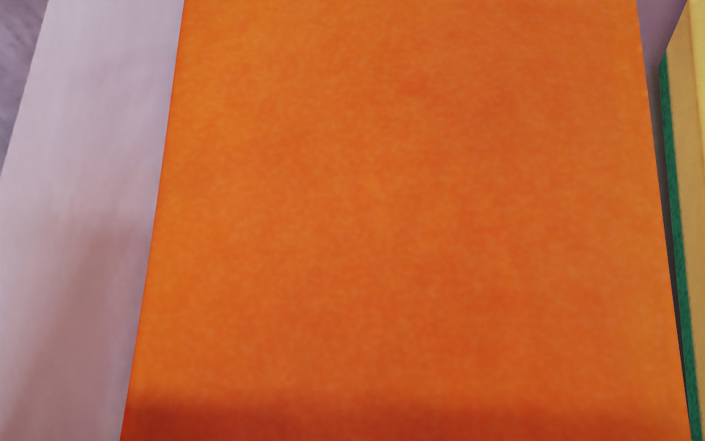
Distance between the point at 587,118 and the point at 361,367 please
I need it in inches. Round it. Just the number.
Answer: 2
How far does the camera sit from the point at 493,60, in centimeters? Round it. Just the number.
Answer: 11
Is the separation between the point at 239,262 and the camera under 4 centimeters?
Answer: No.
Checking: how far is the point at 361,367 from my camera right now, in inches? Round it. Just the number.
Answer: 4
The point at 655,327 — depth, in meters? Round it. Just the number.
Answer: 0.09
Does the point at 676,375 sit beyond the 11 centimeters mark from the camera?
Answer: No.
